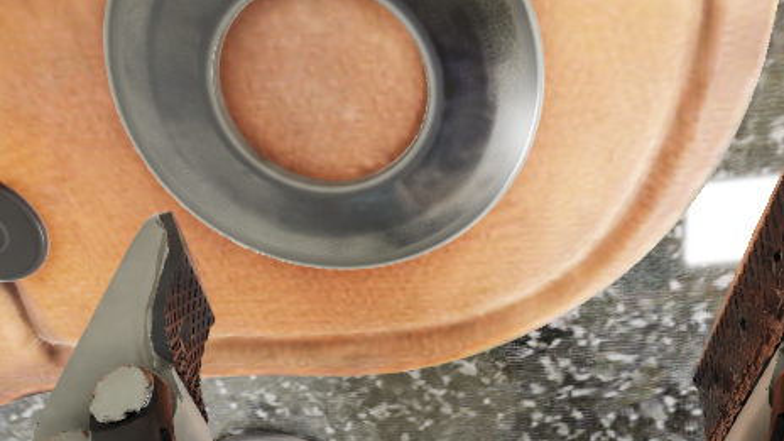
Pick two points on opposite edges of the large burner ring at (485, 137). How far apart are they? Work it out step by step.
Actual size ~ 13.4 cm
Edges: (104, 54), (543, 54)
Size in pixels = 543 - 104 = 439 px
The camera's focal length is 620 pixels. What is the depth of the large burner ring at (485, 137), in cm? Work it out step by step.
Distance from the camera = focal length * actual size / size in pixels = 620 * 13.4 / 439 = 18.9 cm
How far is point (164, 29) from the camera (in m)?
0.183
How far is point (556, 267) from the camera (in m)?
0.219
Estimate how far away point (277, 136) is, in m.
0.202
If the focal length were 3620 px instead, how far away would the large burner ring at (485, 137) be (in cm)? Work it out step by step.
Distance from the camera = focal length * actual size / size in pixels = 3620 * 13.4 / 439 = 110.5 cm
